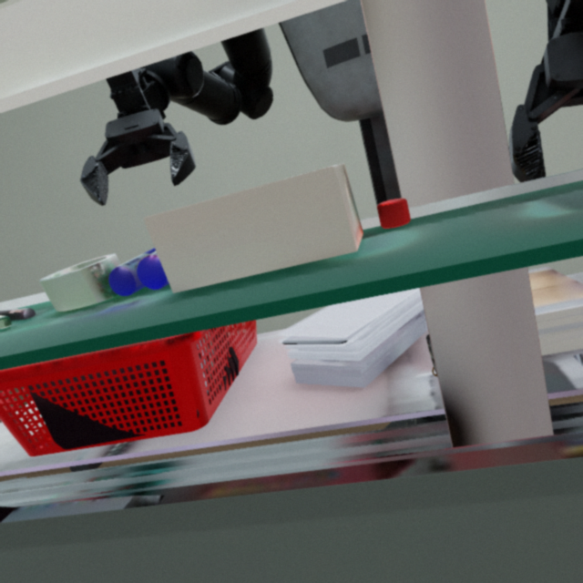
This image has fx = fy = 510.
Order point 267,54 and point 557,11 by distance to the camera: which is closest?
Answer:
point 557,11
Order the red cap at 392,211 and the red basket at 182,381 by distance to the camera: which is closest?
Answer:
the red cap
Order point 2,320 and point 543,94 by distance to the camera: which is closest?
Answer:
point 2,320
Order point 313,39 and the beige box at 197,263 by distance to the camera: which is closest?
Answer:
the beige box at 197,263
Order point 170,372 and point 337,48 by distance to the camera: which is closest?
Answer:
point 170,372
